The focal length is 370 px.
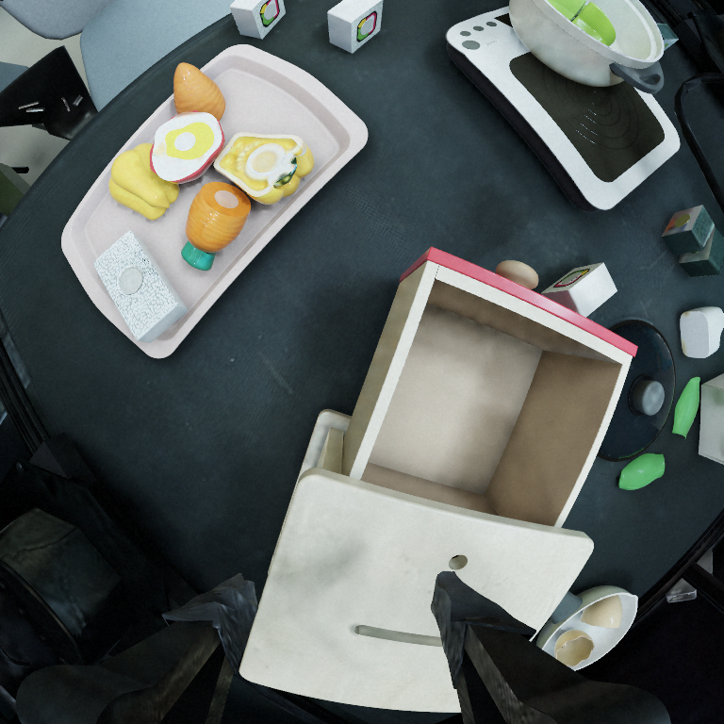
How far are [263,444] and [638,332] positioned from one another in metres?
0.296

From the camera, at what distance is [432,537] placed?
137mm

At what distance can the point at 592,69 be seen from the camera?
0.155 m

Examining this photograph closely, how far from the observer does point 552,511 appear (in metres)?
0.157

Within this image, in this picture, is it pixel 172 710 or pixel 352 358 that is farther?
pixel 352 358

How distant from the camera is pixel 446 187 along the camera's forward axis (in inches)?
8.95

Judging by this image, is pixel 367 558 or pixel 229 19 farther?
pixel 229 19

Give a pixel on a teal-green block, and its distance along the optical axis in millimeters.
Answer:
(677, 237), 215 millimeters

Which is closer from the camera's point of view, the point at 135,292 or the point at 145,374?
the point at 135,292

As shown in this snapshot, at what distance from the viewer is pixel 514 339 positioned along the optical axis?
22.4 cm

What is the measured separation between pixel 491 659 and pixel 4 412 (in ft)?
1.371

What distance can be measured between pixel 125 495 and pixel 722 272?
0.595m

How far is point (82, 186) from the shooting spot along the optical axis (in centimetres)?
21.8

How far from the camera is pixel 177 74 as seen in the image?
0.567 feet

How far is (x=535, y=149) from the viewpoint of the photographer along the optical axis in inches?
8.13

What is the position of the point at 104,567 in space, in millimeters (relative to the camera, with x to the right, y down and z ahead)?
(-195, 156, 200)

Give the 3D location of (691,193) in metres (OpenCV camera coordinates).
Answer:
(0.320, -0.163, 0.229)

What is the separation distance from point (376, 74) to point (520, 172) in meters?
0.129

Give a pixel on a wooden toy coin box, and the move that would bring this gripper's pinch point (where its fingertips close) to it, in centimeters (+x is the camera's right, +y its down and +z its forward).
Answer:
[485, 419], offset (8.6, -3.3, 13.0)
